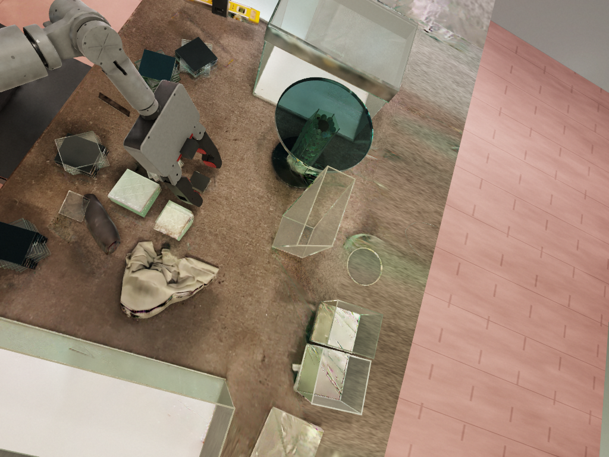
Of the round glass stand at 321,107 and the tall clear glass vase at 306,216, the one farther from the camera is the round glass stand.
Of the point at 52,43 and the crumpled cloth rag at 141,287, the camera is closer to the point at 52,43.
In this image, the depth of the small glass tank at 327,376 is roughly 100 cm.
